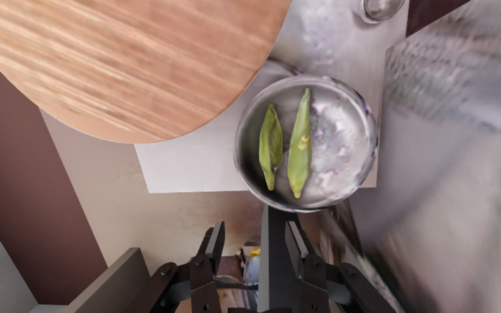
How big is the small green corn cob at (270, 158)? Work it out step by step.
Actual size ~ 18.4 cm
Endpoints: (270, 104), (270, 190)
Size in pixels = 190 - 104 = 86 px
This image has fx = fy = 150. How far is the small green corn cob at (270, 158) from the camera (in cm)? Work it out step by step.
Distance = focal length * actual size / size in pixels = 150 * 18.4 / 86 = 32.1 cm
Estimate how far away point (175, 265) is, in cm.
9.3
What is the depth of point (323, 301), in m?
0.070
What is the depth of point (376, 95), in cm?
30.6
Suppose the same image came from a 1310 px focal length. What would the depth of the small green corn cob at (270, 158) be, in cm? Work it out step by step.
Distance = focal length * actual size / size in pixels = 1310 * 18.4 / 86 = 280.3 cm
